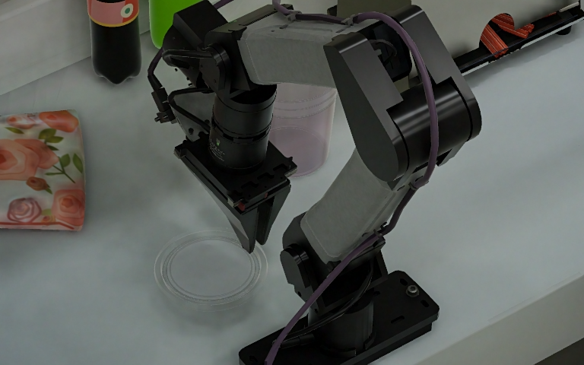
What's the depth of pixel 470,124 in this frame? [centimeters] Tell me briefly.
Answer:
Roughly 193 cm.
Checking: how far is the cola bottle at 119,30 from my camera right now? [centimeters] Tell me briefly.
Answer:
It's roughly 246 cm from the lens.
Give me the depth of pixel 7,20. [centimeters] Tell me briefly.
Answer:
It's roughly 246 cm from the lens.
Compute the depth of pixel 499,364 in camera coordinates. [centimeters] Tell me briefly.
Answer:
I'd say 233 cm.
Give me the depth of pixel 208,120. [centimeters] Tell me briefly.
Answer:
Its depth is about 227 cm.
